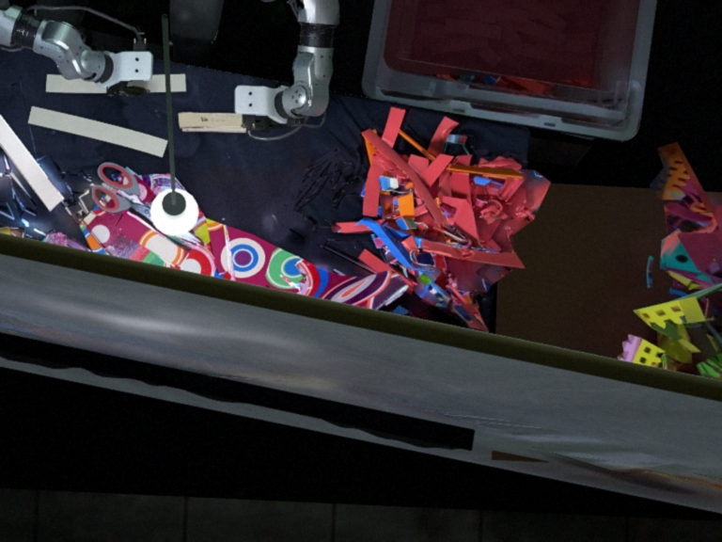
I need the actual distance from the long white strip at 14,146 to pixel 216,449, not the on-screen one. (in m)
0.96
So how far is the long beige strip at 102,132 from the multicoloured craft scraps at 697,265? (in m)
1.13
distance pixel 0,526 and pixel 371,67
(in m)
1.21
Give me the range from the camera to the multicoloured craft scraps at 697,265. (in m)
4.77
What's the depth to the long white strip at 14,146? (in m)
4.51
